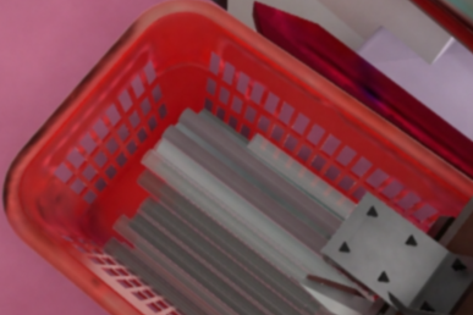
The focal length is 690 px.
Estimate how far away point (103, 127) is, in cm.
41.8
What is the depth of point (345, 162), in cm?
40.2
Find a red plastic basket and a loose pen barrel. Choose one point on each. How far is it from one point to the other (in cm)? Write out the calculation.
Red plastic basket: pixel (43, 210), depth: about 33.6 cm
Loose pen barrel: pixel (207, 226), depth: about 36.2 cm
Gap across the image: about 8.2 cm
Depth gap = 36.2 - 33.6 = 2.6 cm
Distance = sqrt(gap across the image^2 + depth gap^2) = sqrt(8.2^2 + 2.6^2) = 8.6 cm
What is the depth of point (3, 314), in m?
0.394
